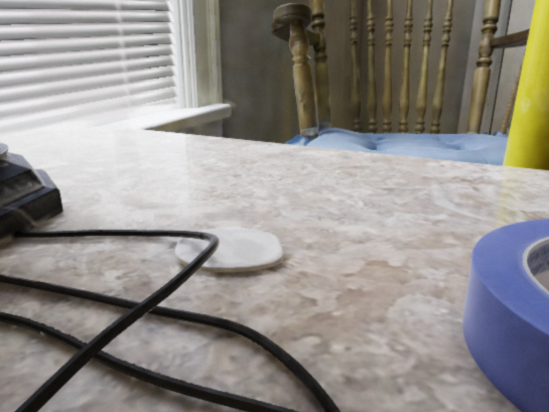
- measured distance the wooden chair at x=295, y=22 to the surface at x=396, y=87: 97 cm
- closest between the surface at x=260, y=286 and the wooden chair at x=295, y=22: the surface at x=260, y=286
- the surface at x=396, y=87 observed depth: 173 cm
- farther from lens, the surface at x=334, y=400 or the surface at x=329, y=178: the surface at x=329, y=178
- the surface at x=340, y=37 vs the surface at x=261, y=192 farther: the surface at x=340, y=37
- distance from camera to the surface at x=86, y=163: 37 cm
- the surface at x=329, y=178 to the surface at x=340, y=37 straight line: 135 cm
